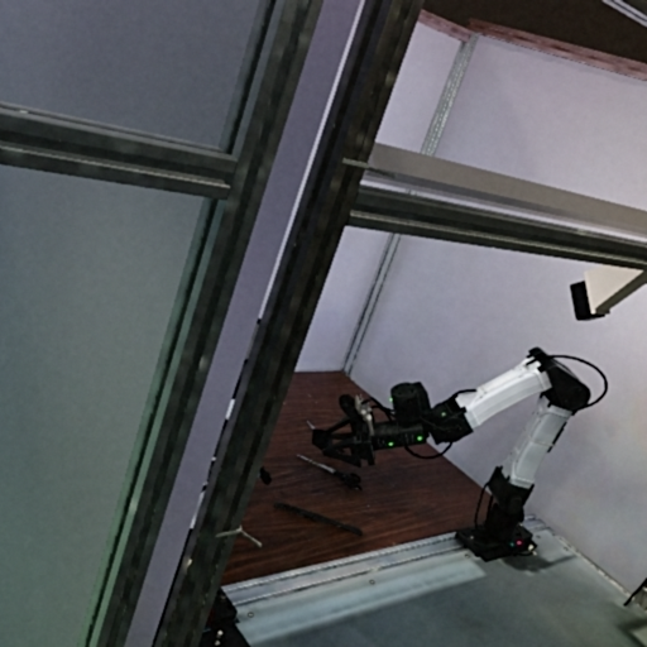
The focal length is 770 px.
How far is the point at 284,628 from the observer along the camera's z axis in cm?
122.8

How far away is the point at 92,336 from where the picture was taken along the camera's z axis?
759mm

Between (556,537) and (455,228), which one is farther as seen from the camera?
(556,537)

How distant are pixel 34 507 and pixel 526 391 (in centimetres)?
98.4

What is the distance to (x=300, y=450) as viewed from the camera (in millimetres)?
1775

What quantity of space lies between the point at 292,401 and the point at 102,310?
1.28 meters

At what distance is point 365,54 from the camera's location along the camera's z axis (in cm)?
55.6

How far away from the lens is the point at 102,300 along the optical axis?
2.441 feet

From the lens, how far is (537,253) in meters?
0.78

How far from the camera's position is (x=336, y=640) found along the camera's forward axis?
1242 mm

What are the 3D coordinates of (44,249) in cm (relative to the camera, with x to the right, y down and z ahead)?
(-31.0, -8.2, 85.8)

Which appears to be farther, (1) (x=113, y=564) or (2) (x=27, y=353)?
(2) (x=27, y=353)

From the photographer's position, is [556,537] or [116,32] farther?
[556,537]

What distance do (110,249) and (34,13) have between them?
36.2 centimetres

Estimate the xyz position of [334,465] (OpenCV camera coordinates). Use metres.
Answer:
(0.025, 0.325, 1.762)

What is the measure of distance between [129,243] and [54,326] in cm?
18.4

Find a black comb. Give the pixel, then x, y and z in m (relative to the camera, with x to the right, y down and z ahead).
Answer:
(322, 520), at (-0.001, 0.392, 1.539)

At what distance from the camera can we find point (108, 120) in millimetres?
747
